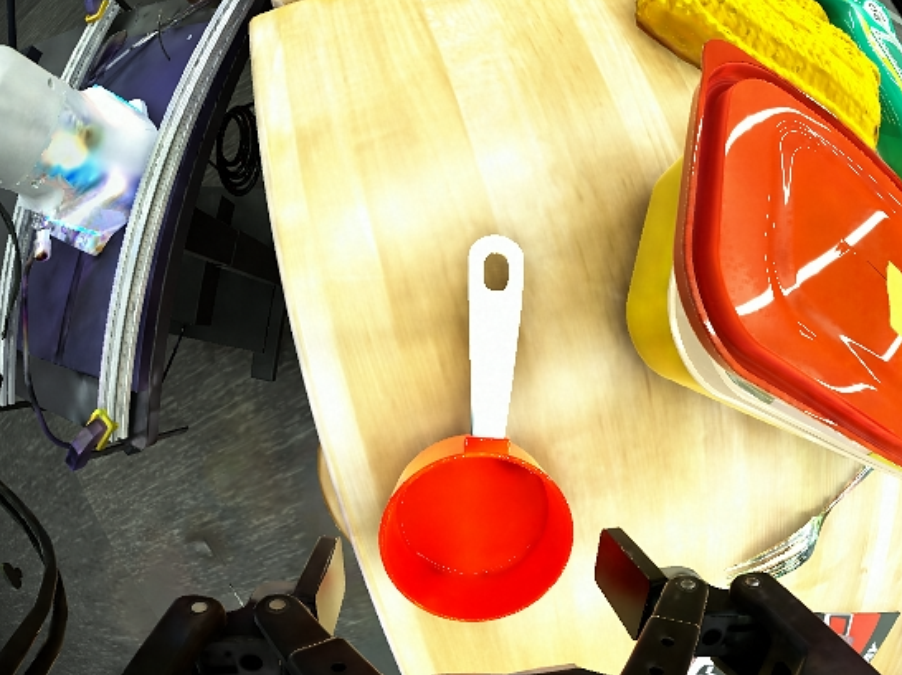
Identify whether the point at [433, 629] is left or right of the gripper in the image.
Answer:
Left.
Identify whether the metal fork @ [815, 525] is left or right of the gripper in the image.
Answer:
Right.
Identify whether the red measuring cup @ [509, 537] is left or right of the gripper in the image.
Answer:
Right.
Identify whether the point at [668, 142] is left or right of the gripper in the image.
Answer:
Right.
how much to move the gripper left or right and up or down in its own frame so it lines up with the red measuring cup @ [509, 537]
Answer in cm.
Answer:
Right by 2.0 cm, down by 1.4 cm.
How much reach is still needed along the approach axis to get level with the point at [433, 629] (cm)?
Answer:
3.8 cm.
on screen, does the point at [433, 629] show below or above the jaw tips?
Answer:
Below.
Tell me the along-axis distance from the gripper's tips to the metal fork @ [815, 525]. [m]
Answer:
0.016 m.
